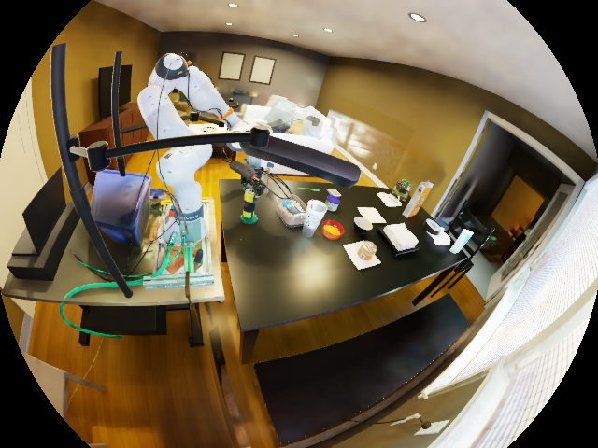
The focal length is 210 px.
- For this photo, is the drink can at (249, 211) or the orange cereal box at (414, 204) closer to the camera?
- The drink can.
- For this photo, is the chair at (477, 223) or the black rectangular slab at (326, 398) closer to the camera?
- The black rectangular slab.
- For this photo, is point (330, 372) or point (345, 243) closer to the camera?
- Point (330, 372).
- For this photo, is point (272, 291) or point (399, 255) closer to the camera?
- Point (272, 291).
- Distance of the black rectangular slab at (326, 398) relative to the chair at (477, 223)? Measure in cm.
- About 184.9 cm.
